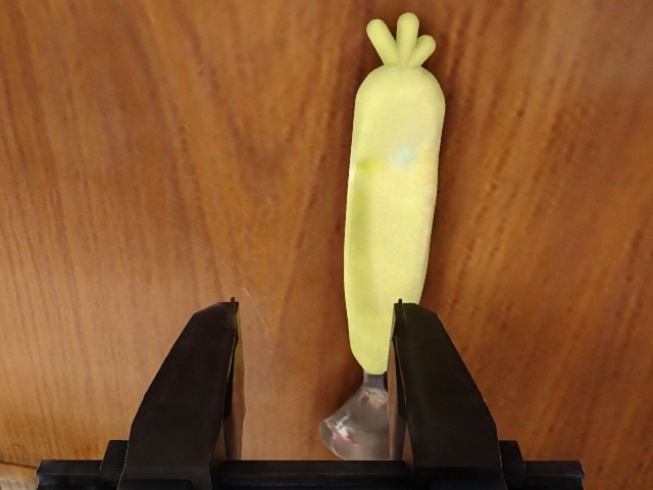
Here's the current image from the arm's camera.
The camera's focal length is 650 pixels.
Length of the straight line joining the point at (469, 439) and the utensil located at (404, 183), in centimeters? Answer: Approx. 6.0 cm.
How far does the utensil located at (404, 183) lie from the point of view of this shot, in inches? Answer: Approx. 5.9 in.
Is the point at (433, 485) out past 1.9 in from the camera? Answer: Yes.
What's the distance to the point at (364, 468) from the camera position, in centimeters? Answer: Approx. 11.9 cm.
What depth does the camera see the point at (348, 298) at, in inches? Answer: Approx. 6.7 in.
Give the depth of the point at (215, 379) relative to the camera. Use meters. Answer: Approx. 0.125 m.
